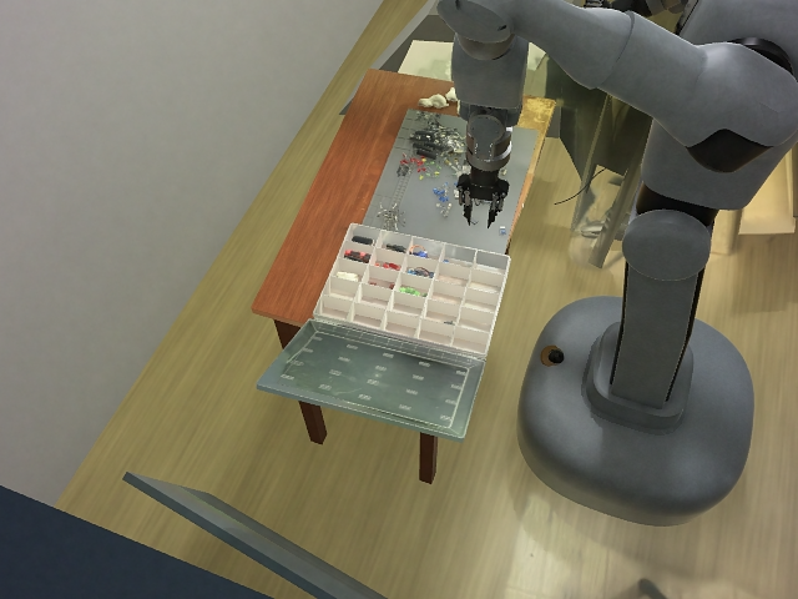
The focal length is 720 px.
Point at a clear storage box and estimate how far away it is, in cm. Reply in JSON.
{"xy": [331, 367], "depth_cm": 118.6}
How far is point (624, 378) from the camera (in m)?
1.61
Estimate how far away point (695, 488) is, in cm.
164.3
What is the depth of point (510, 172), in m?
1.55
